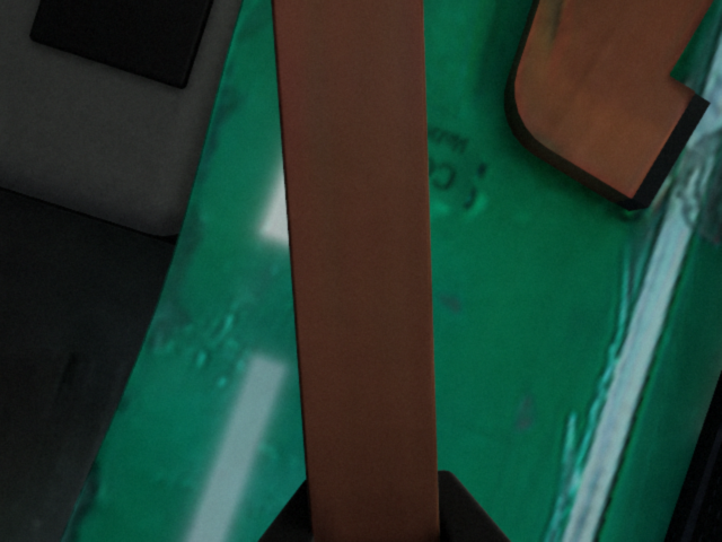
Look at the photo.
- Now find how far pixel 419,97 is from the wooden block at 334,120.
- About 0.9 cm.
- camera distance: the wooden block at 334,120 less than pixel 192,35? Answer yes or no.
- Yes.
- Given 140 cm, is pixel 36,87 nearer the camera than that? Answer yes or no.
- Yes.
